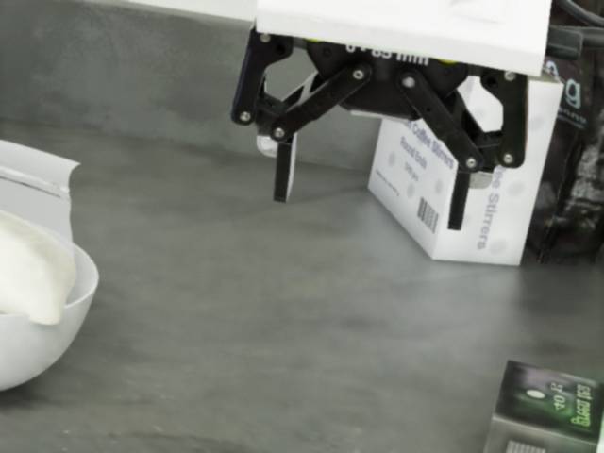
### what depth is point column 333, row 286 at
(Unit: m) Format: JSON
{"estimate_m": 1.59}

### Give me the range from the camera to point column 440, row 241. (Unit: m) Format: JSON
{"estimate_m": 1.67}

### I want to know how far point column 587, row 273 is from the camera. (Unit: m) Format: JSON
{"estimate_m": 1.72}

### Can you see whether point column 125, row 355 or point column 387, row 112 is farther from the camera? Format: JSON
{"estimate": "point column 125, row 355"}

### How far into the scene is point column 412, row 393, counting from the camera? (Unit: m) Format: JSON
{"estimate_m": 1.44}

### Under 0.6 m from the camera, point column 125, row 360? Format: JSON
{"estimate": false}

### Can you measure point column 587, row 273 to point column 125, row 360? (Unit: m) Format: JSON
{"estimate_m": 0.45}

